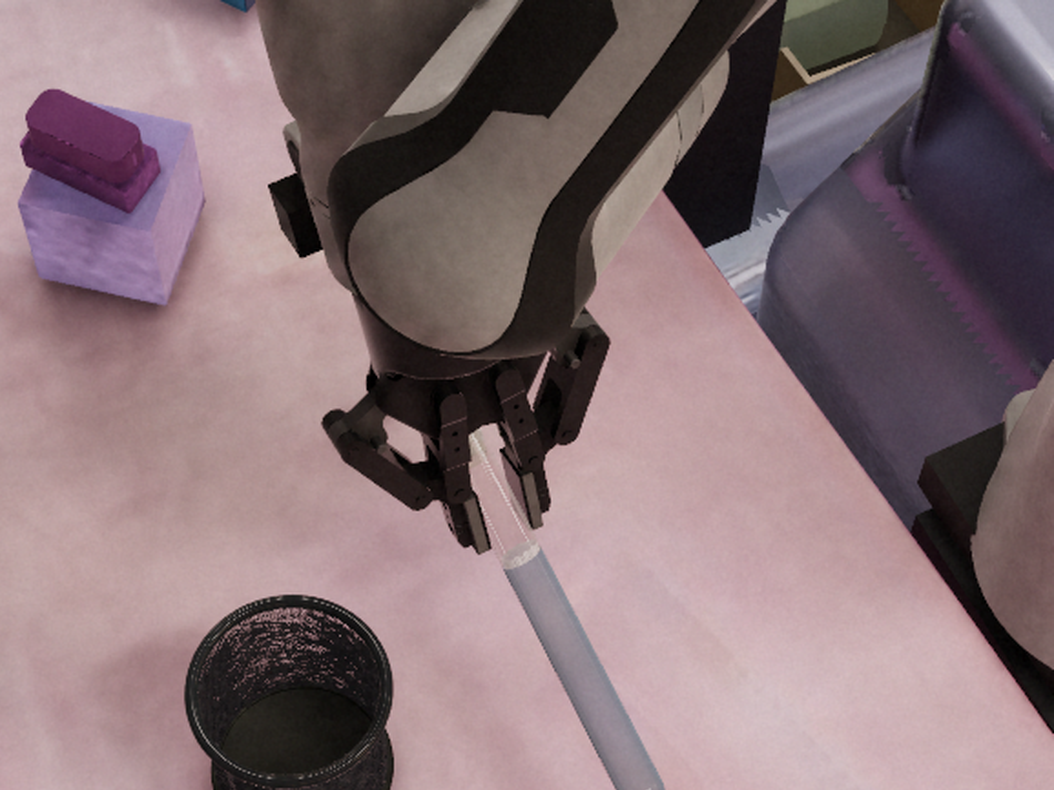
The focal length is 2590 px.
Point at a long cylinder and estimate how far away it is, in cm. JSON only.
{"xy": [622, 772], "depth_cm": 113.2}
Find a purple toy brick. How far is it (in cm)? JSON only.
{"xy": [106, 157], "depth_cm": 124.9}
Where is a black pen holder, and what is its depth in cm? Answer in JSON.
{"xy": [287, 734], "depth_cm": 121.8}
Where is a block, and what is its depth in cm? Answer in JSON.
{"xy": [51, 214], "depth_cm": 128.1}
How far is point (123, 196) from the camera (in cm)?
126.4
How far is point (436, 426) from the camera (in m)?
1.123
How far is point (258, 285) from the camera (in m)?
1.341
